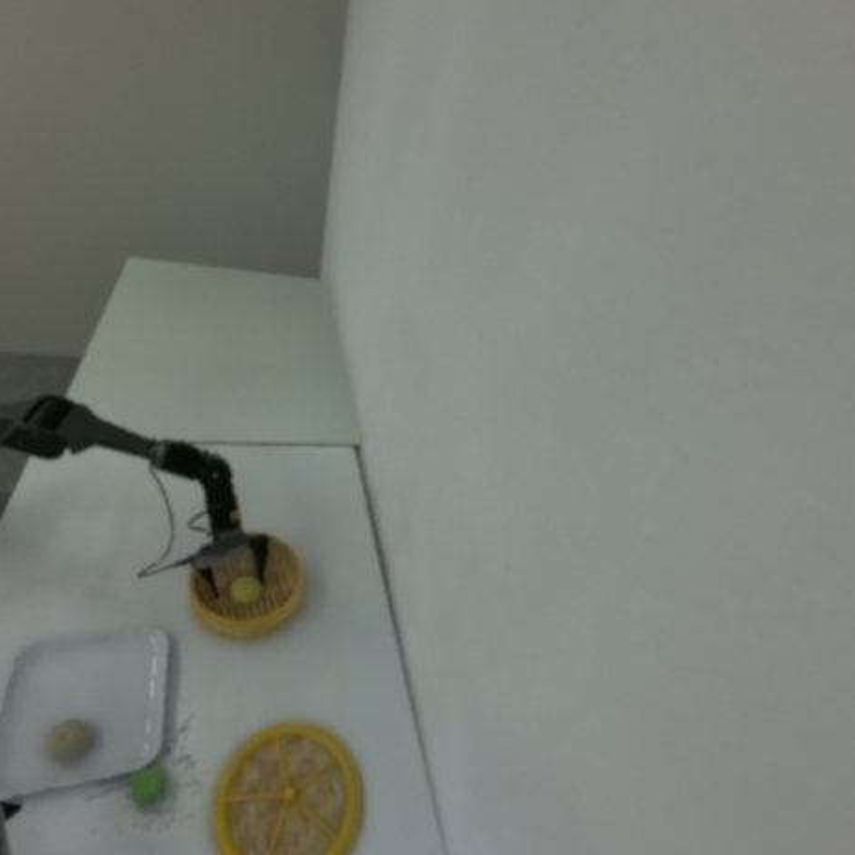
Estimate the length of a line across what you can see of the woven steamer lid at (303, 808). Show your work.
Real size ≈ 21.2 cm
Edges: (212, 808), (359, 808)
Size in the image = 359 - 212 = 147 px
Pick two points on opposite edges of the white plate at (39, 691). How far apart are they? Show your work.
Real size ≈ 23.1 cm
Edges: (64, 639), (82, 783)
Size in the image = sqrt((82 - 64)^2 + (783 - 639)^2) = 145 px
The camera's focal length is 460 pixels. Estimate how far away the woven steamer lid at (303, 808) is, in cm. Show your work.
Depth = focal length * real size / size in the image = 460 * 21.2 / 147 = 66.3 cm
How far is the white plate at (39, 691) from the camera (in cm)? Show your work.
Depth = focal length * real size / size in the image = 460 * 23.1 / 145 = 73.3 cm
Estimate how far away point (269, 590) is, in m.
0.909
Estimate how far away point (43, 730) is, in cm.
68.9
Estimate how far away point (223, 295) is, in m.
1.848
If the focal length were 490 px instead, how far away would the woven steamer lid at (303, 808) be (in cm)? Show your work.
Depth = focal length * real size / size in the image = 490 * 21.2 / 147 = 70.7 cm
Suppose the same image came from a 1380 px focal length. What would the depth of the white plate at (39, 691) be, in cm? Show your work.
Depth = focal length * real size / size in the image = 1380 * 23.1 / 145 = 219.8 cm
